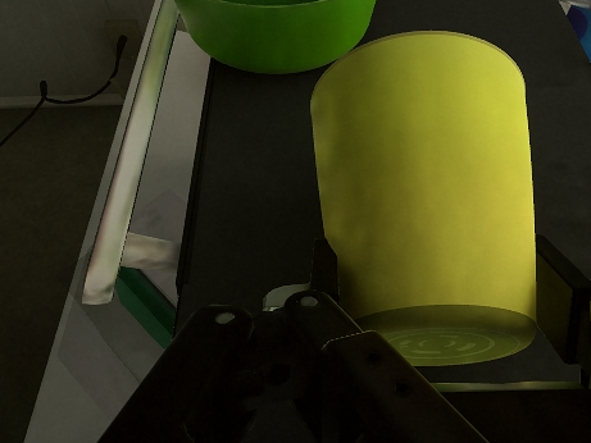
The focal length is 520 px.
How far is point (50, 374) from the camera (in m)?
0.373
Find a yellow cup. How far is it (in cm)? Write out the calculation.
Pixel: (404, 131)
Opposite edges: (412, 32), (439, 365)
Size in pixels = sqrt((439 - 412)^2 + (365 - 32)^2) = 334 px
True size ≈ 10.0 cm
Depth = focal length * true size / size in pixels = 520 * 10.0 / 334 = 15.6 cm
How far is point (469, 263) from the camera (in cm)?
12.9
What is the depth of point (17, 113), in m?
1.565
